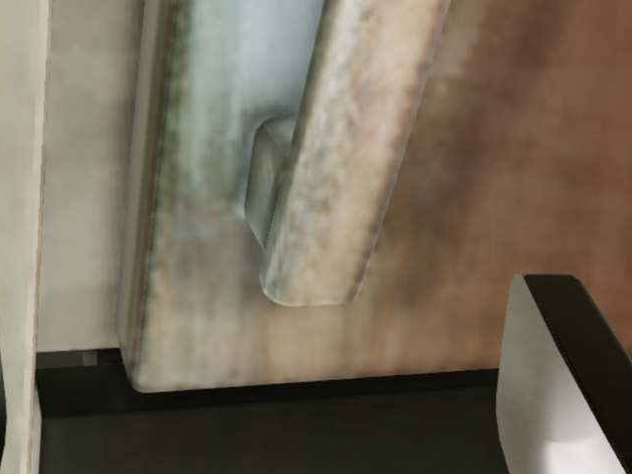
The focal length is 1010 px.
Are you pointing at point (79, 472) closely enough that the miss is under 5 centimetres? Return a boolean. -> false
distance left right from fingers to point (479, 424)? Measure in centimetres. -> right 7 centimetres
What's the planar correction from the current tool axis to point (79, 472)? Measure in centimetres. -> left 4 centimetres, down 11 centimetres
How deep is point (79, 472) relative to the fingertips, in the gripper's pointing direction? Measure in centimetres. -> ~9 centimetres
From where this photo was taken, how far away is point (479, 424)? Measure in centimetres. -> ~27 centimetres
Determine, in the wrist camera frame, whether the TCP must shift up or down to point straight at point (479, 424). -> down
